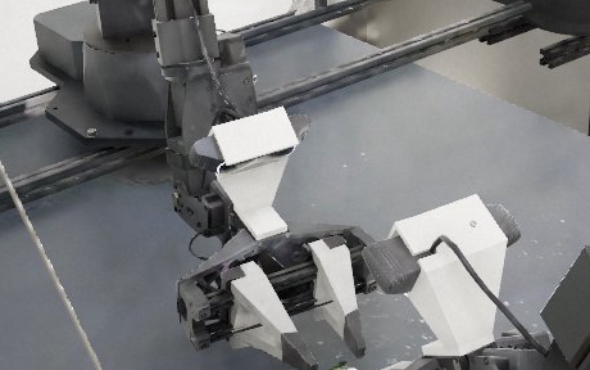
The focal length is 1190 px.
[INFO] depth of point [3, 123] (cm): 127.5
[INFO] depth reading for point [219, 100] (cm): 93.3
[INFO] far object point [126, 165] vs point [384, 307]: point [126, 165]
